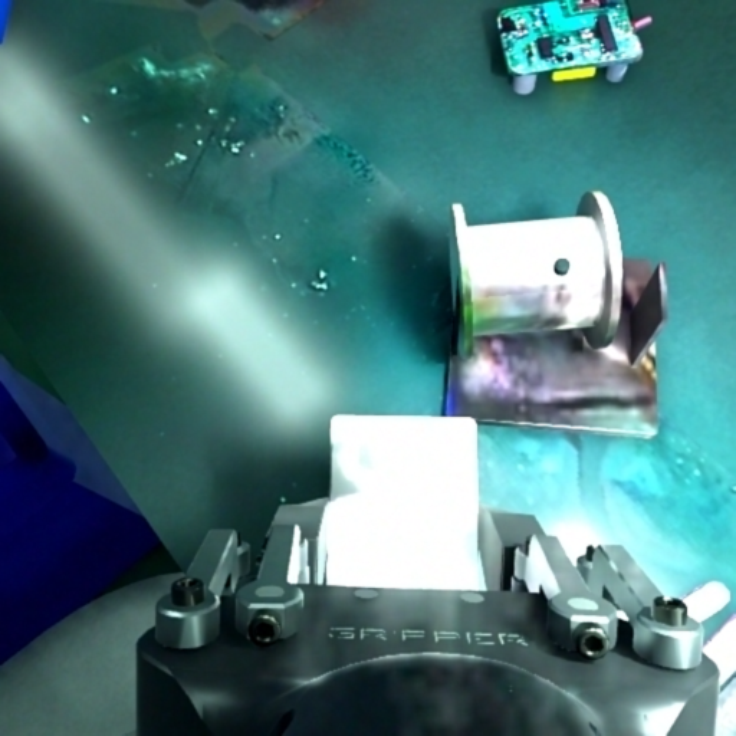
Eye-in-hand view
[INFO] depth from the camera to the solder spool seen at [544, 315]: 0.27 m
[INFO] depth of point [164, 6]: 0.41 m
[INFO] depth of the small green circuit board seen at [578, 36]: 0.35 m
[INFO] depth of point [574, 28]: 0.35 m
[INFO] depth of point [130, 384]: 0.32 m
